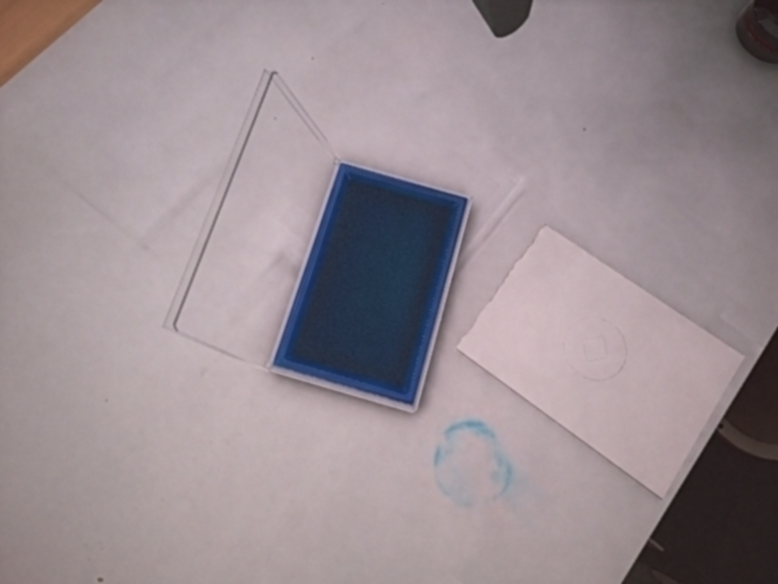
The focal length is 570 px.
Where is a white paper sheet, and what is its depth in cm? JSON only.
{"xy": [644, 383], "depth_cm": 34.9}
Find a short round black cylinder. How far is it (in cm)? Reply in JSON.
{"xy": [740, 26], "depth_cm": 41.4}
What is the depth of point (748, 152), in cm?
39.5
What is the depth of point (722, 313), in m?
0.364
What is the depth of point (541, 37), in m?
0.411
